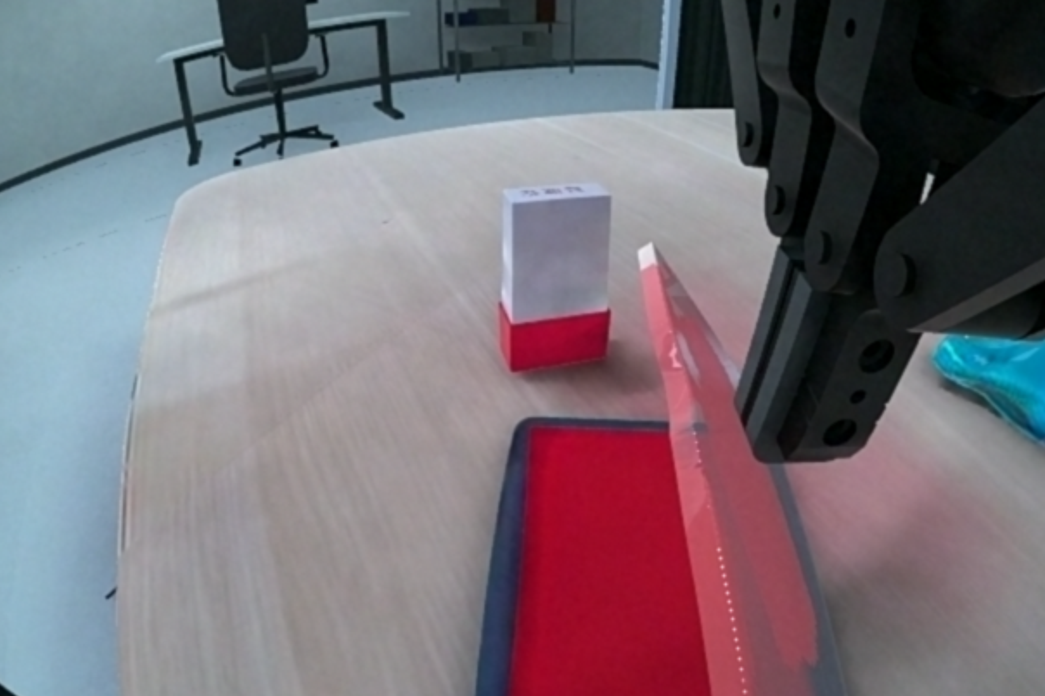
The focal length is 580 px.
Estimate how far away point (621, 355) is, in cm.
22.0
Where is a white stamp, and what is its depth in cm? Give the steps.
Pixel: (554, 290)
Edge pixels: (503, 277), (608, 278)
Apparent span = √((608 - 503)² + (278 - 277)²) = 105 px
Real span ≈ 3.7 cm
Distance = focal length · real span / apparent span = 580 · 3.7 / 105 = 20.4 cm
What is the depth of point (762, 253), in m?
0.295
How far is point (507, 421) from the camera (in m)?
0.191
